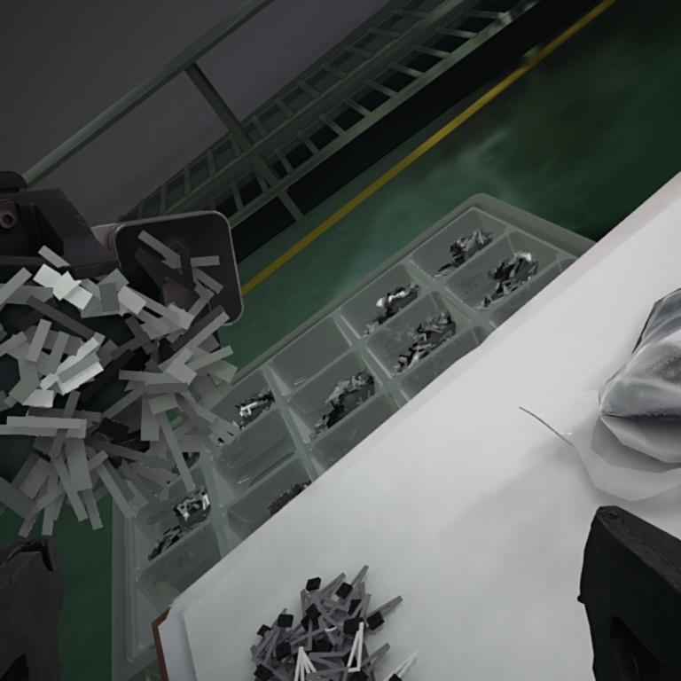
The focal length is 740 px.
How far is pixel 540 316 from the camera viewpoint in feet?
1.37

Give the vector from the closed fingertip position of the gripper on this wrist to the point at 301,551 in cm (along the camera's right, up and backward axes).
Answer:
(-1.7, -8.1, -28.8)

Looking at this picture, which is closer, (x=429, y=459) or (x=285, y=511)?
(x=429, y=459)

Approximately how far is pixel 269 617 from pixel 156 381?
9.09 inches

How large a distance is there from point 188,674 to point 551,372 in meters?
0.24

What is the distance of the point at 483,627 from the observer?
28.7 cm

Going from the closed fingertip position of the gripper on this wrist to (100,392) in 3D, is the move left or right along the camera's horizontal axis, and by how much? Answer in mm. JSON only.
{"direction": "left", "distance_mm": 51}

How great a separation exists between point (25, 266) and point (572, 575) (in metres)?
0.22

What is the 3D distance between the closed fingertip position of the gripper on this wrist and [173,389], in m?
0.08

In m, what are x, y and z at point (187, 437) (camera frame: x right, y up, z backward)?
(-0.036, -0.023, -0.176)

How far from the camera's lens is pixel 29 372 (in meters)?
0.16

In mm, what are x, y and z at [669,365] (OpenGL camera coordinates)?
(118, -9, -267)

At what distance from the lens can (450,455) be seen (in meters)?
0.37

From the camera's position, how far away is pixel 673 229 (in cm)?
40.7

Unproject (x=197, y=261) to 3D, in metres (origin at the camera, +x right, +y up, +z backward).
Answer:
(-0.033, 0.018, -0.170)

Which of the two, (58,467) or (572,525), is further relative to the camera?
(572,525)

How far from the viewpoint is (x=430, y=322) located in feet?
2.62

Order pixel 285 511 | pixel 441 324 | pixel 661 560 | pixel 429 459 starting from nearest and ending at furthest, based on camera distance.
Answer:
pixel 661 560 < pixel 429 459 < pixel 285 511 < pixel 441 324

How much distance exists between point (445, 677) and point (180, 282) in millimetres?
196

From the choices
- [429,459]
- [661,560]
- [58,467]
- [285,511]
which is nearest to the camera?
[661,560]

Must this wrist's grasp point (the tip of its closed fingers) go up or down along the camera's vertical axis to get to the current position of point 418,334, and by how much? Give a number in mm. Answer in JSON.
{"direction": "up", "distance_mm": 35}

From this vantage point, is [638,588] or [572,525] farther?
[572,525]

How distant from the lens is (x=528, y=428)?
353 millimetres

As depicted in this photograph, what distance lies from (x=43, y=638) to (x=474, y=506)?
10.47 inches

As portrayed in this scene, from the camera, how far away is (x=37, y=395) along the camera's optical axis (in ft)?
0.53

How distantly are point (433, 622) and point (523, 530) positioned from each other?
0.05 meters

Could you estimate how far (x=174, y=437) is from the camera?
173 mm
